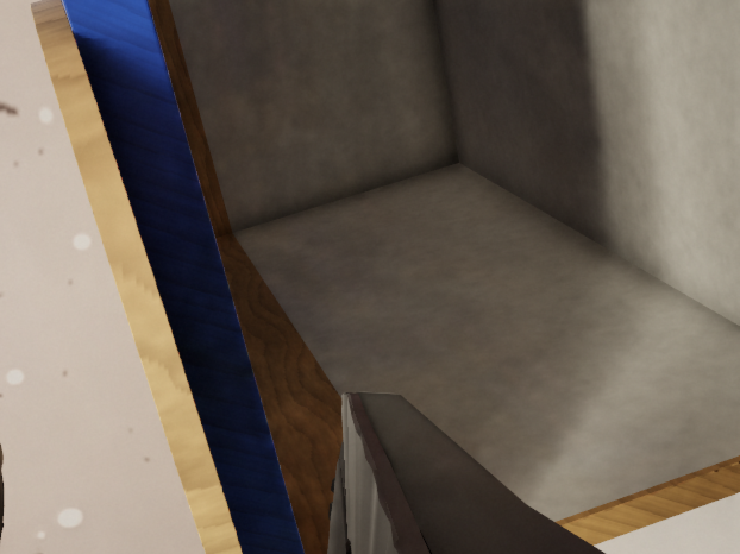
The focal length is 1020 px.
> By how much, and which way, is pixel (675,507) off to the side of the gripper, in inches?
3.6 inches to the right, roughly.
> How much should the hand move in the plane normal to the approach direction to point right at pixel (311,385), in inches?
Aligning the claw with pixel (311,385) in the gripper's frame takes 0.7 inches to the right and 3.9 inches down.
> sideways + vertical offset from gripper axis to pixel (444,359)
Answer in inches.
Move 2.1 inches to the right and 3.5 inches down.
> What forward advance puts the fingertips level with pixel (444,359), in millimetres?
166 millimetres forward.
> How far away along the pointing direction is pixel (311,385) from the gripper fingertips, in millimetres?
I'd say 166 millimetres.
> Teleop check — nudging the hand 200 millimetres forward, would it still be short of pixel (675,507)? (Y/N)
N
